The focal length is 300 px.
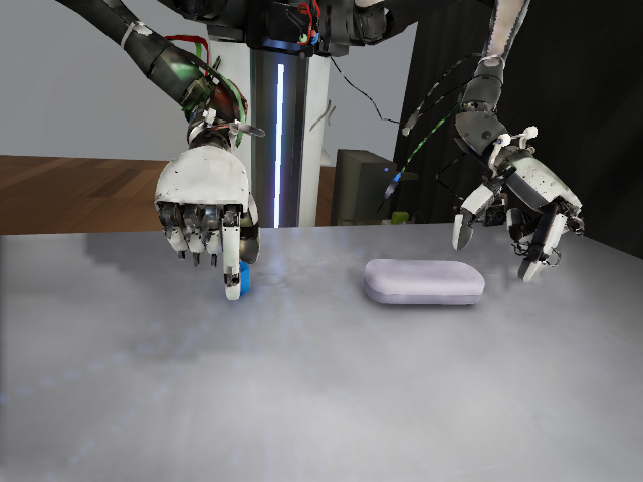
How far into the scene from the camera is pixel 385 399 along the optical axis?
10.56 inches

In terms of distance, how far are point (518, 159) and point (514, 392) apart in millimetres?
314

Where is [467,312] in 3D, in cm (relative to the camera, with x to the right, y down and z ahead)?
(19.2, 9.4, 39.5)

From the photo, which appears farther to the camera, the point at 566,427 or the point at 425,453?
the point at 566,427

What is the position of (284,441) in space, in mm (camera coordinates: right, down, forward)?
(-28, 152, 228)

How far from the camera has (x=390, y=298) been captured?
386mm

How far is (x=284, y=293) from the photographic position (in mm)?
400

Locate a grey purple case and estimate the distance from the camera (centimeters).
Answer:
(418, 275), 39.4 centimeters

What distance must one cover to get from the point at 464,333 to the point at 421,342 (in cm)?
6.1

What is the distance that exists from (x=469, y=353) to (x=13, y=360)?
0.443 meters

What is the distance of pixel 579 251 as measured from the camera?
618 millimetres

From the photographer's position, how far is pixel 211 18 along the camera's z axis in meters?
0.593

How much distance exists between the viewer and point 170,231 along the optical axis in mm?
293

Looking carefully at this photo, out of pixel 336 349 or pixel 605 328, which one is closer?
pixel 336 349

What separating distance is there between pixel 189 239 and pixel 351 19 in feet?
1.978

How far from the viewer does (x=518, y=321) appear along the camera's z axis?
1.269 ft

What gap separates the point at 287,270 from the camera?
454mm

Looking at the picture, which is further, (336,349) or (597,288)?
(597,288)
